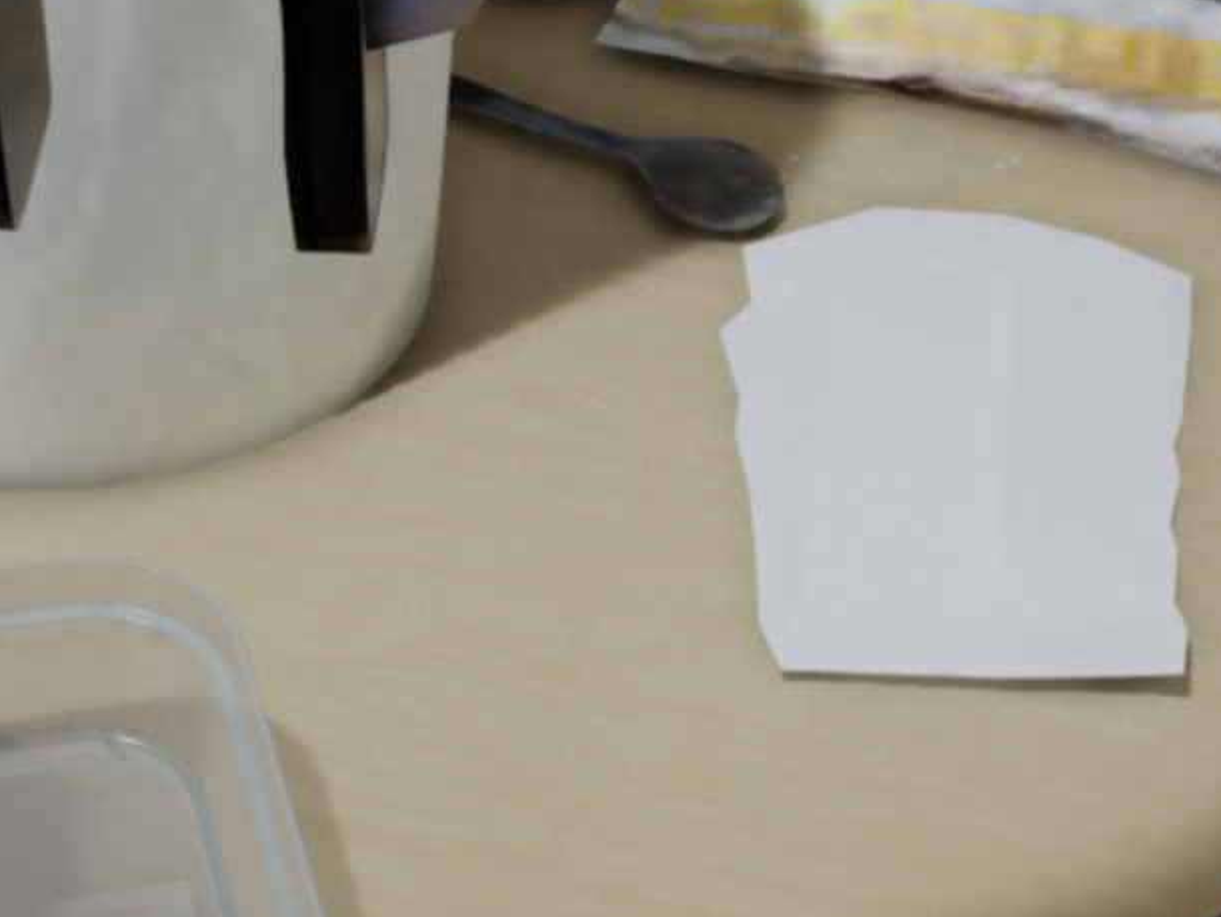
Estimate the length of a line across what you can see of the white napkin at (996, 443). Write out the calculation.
Real size ~ 11.1 cm
Endpoints: (736, 440), (1172, 446)
Size in the image = sqrt((1172 - 736)**2 + (446 - 440)**2) = 436 px
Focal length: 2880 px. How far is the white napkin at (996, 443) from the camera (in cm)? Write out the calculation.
Depth = focal length * real size / size in the image = 2880 * 11.1 / 436 = 73.3 cm
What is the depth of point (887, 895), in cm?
60.3
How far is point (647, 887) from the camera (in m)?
0.594
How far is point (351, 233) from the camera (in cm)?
28.2
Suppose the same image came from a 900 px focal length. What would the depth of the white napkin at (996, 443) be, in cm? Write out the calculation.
Depth = focal length * real size / size in the image = 900 * 11.1 / 436 = 22.9 cm
